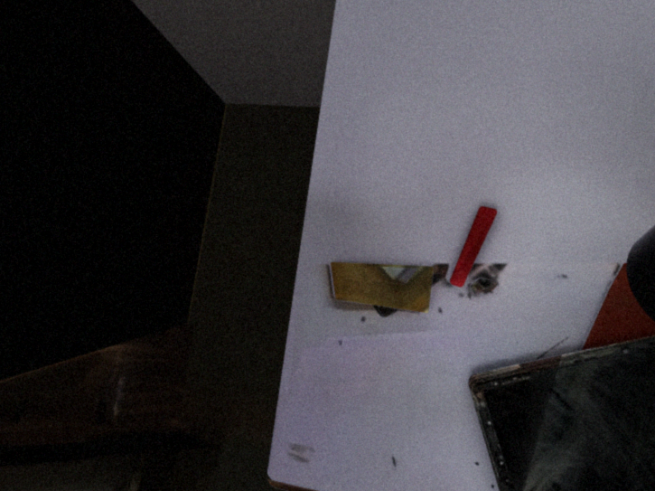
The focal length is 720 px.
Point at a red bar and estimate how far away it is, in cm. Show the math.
Pixel: (477, 236)
Opposite edges: (457, 286), (489, 207)
Apparent size = sqrt((489 - 457)^2 + (286 - 207)^2) = 85 px
Physical size: about 7.4 cm
Distance from the camera = focal length * physical size / apparent size = 720 * 7.4 / 85 = 62.7 cm
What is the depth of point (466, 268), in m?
0.61
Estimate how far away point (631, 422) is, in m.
0.54
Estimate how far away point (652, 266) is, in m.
0.34
